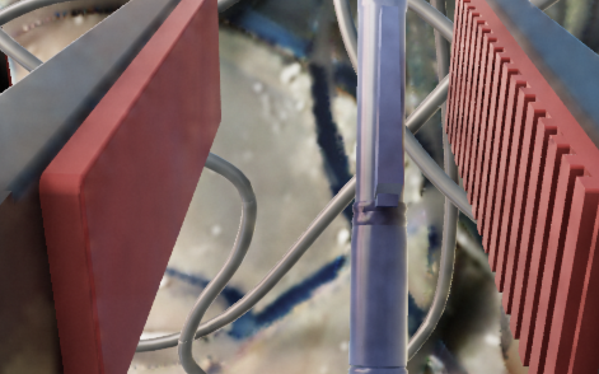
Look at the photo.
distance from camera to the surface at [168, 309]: 0.326 m
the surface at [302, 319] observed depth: 0.324 m
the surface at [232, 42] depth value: 0.317 m
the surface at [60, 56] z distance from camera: 0.080 m
